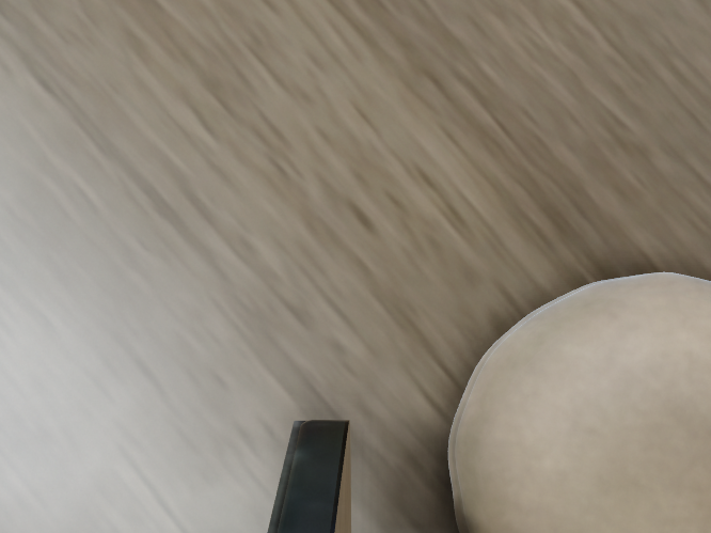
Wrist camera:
Distance of point 565,21 from the gripper fingertips, in cm? Digits only.
6.5
